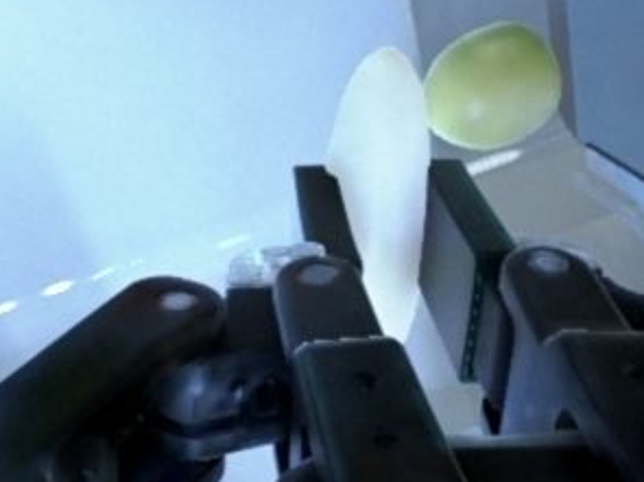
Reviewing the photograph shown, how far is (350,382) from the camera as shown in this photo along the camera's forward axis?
9.9cm

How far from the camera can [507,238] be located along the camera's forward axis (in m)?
0.144

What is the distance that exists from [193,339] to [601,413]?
46 mm

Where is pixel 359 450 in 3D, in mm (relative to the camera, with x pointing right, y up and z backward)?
(3, -19, -90)

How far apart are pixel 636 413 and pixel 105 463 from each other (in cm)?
5.4

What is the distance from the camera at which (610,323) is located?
0.388ft

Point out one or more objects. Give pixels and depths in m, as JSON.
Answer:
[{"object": "light green fruit", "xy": [518, 81], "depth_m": 0.307}]

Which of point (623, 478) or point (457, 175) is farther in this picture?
point (457, 175)

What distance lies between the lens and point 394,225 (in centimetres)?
16.4

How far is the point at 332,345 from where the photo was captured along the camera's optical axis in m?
0.105

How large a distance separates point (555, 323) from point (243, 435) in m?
0.041

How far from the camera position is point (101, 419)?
10.4 centimetres

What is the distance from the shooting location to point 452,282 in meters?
0.150

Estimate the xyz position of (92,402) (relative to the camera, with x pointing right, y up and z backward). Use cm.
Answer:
(-2.4, -1.7, -10.2)

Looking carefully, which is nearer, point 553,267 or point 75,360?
point 75,360

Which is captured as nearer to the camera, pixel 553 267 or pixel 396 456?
pixel 396 456

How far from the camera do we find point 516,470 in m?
0.098

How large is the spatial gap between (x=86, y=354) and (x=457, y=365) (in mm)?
61
